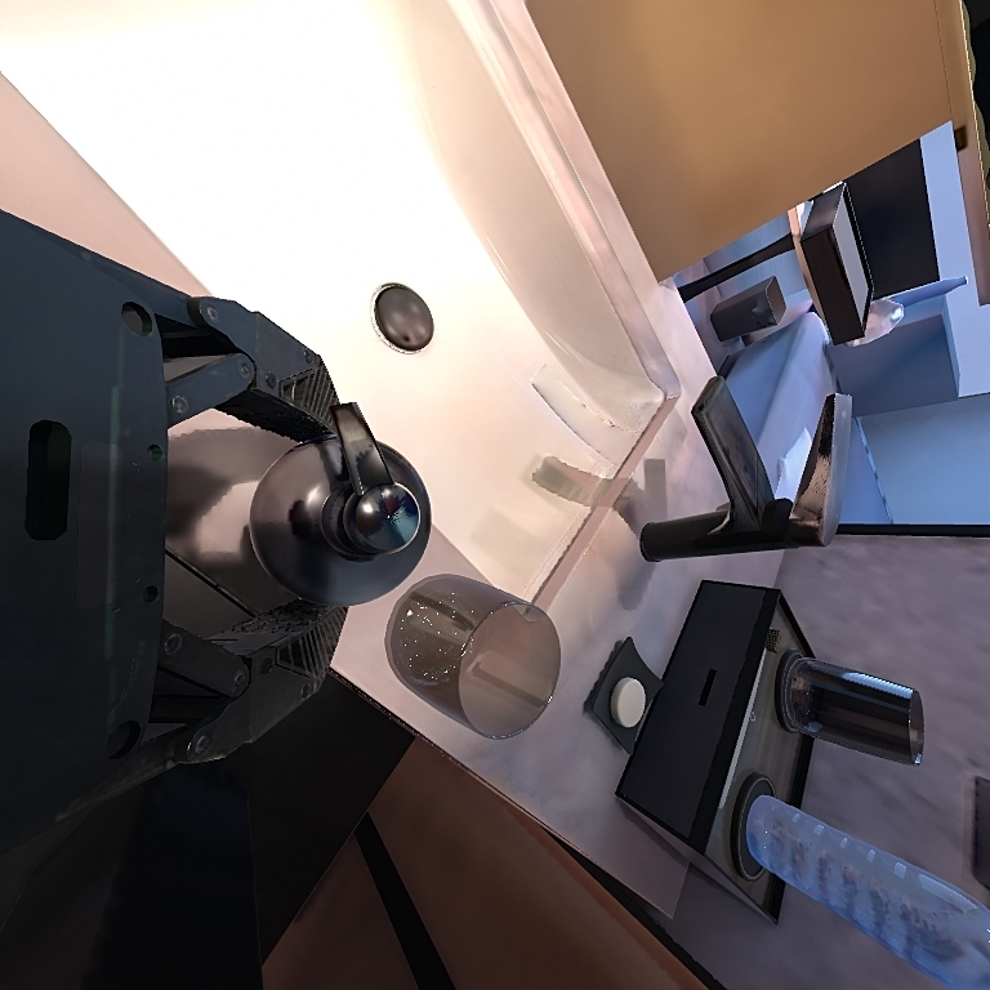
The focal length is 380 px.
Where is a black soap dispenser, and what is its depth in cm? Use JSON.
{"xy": [359, 499], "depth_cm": 11.4}
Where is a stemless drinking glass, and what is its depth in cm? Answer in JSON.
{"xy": [504, 668], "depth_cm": 25.5}
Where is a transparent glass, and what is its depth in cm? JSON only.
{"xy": [874, 705], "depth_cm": 36.1}
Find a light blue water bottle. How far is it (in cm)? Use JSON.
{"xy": [829, 861], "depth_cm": 30.4}
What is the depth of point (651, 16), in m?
0.33
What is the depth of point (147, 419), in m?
0.07
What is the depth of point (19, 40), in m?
0.23
